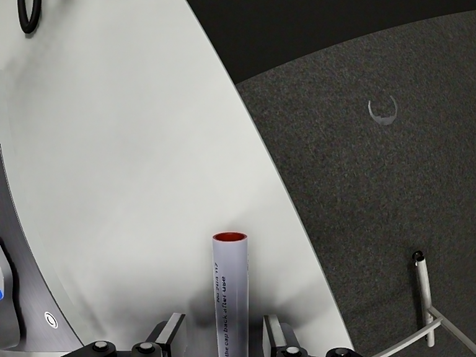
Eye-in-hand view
Ignoring left-right and up-down, how far ahead of the fingers along the tool axis is the point at (70, 282), in metres? Answer: 0.012
how far is the point at (85, 326) away from the gripper tips
[metres] Answer: 0.112
Across and up/down, how far is the point at (70, 282) from where the TCP is pointing, in metres? Answer: 0.113 to the left, 0.013 up
How far is it, along the gripper's heading, from the fingertips to the point at (69, 258), in metres? Answer: 0.008
